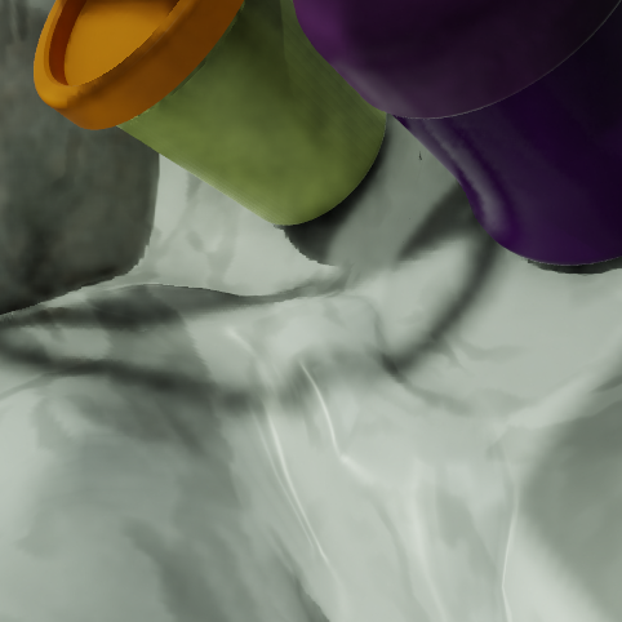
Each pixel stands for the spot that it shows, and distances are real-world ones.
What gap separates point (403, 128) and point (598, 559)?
0.308 feet

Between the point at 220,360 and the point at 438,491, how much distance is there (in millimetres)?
52

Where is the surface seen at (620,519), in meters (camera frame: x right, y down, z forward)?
(0.041, 0.028, 0.114)

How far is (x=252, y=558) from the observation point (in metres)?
0.133

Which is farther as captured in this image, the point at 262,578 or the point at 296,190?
the point at 296,190

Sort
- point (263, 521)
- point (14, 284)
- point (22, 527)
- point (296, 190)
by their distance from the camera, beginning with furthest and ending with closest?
point (14, 284) > point (296, 190) > point (263, 521) > point (22, 527)

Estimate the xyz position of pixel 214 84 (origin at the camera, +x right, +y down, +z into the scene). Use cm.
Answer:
(-1.6, -3.8, 14.1)

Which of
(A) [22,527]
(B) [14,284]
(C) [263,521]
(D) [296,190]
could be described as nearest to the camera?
(A) [22,527]

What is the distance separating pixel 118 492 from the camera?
0.127 m

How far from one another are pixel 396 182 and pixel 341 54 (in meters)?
0.067

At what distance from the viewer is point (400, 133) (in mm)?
172

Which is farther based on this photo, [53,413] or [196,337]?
[196,337]

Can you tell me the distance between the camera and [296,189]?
165mm

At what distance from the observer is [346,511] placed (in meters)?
0.136

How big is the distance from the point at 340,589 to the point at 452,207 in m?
0.070

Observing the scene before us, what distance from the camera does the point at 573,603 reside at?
0.113 meters

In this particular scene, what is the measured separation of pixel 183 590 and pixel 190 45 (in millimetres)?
80

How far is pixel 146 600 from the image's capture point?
0.109m

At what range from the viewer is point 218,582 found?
12.2cm

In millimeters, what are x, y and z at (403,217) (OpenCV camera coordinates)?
(18, -18, 162)

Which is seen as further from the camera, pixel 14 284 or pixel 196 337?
pixel 14 284

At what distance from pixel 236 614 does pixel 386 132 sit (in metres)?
0.101

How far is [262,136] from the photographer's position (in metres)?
0.152
